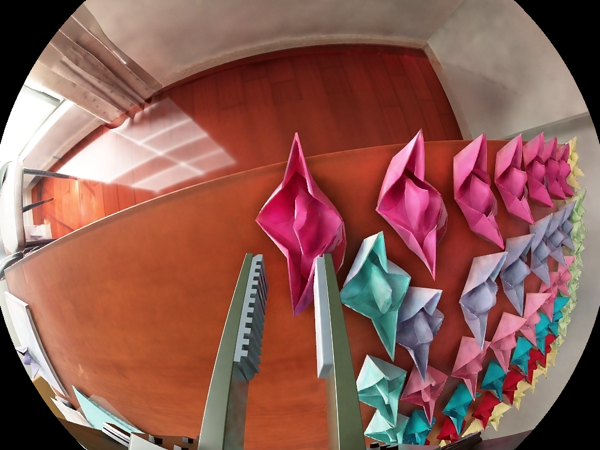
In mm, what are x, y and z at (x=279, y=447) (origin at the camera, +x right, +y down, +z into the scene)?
(-20, 220, 128)

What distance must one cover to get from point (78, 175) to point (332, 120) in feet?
4.858

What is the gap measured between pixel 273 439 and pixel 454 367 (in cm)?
17.6

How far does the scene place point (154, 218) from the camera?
11.2 centimetres

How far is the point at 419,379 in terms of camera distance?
0.116 metres

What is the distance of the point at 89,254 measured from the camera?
0.108 meters

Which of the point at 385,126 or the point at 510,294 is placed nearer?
the point at 510,294

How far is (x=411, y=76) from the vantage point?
2.838 feet

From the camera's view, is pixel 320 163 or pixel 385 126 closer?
pixel 320 163

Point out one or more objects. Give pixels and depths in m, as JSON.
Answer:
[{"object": "turquoise paper boat", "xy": [375, 285], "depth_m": 0.108}, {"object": "blue-grey paper boat", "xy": [542, 231], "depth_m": 0.114}, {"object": "magenta paper boat", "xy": [303, 231], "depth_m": 0.096}, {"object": "teal paper boat", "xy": [489, 376], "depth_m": 0.128}, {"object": "pink paper boat", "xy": [413, 385], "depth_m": 0.117}]

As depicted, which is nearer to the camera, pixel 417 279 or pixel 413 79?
pixel 417 279

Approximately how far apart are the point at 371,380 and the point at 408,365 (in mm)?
51

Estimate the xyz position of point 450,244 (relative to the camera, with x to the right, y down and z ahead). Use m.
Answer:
(0.107, 0.014, 0.126)

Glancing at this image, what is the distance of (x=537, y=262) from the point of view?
0.118 meters

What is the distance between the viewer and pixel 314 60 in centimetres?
83.0

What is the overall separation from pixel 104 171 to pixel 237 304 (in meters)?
1.290

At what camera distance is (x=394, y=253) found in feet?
0.403

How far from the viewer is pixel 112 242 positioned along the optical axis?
0.110 metres
